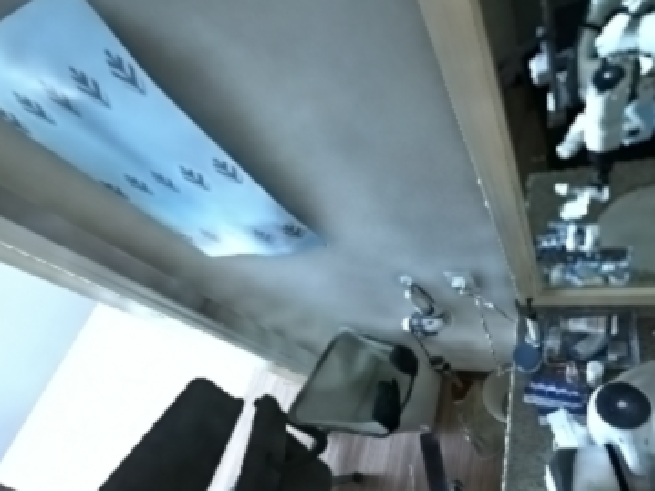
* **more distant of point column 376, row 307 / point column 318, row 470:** Point column 318, row 470
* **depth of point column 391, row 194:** 761 millimeters
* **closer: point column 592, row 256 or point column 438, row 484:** Point column 438, row 484
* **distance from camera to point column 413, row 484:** 1580 millimeters
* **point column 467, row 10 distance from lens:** 432 millimeters
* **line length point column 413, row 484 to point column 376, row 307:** 1013 millimeters
